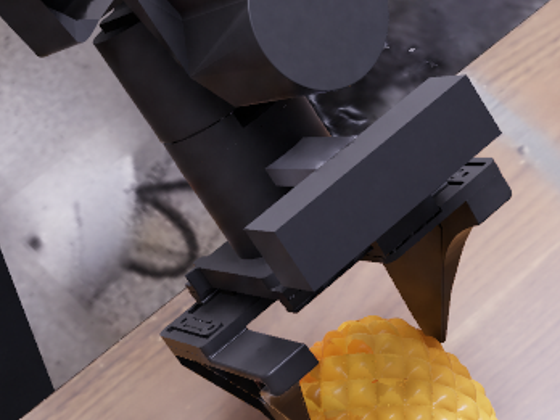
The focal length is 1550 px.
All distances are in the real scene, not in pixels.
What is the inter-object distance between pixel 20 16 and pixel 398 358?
0.739 feet

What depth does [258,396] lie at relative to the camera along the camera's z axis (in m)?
0.64

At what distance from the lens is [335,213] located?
51.9cm

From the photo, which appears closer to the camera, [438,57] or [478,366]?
[478,366]

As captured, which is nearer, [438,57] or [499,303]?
[499,303]

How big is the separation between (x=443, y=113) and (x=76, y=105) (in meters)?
1.40

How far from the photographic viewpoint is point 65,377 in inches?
67.44

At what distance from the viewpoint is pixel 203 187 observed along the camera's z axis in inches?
23.50

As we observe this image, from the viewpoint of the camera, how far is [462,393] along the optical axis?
67.5cm

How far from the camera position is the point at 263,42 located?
508 mm

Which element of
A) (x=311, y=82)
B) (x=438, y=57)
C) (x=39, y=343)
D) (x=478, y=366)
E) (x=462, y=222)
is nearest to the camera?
(x=311, y=82)

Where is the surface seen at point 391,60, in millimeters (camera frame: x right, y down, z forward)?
(104, -139, 1451)

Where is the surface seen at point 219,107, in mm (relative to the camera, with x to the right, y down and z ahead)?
(-22, -38, 577)

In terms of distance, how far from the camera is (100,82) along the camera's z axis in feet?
6.28

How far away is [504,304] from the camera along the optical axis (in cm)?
77.7

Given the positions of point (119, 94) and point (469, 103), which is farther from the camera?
point (119, 94)

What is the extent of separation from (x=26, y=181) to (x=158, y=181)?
0.519 feet

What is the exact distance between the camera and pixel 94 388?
2.492ft

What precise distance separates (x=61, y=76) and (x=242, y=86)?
1413 millimetres

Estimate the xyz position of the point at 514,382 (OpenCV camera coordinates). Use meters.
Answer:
(0.113, 0.083, 0.755)

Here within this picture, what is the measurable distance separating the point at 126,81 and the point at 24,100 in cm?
134.4

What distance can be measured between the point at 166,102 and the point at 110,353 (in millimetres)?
224

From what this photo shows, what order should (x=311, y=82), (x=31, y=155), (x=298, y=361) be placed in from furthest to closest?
1. (x=31, y=155)
2. (x=298, y=361)
3. (x=311, y=82)
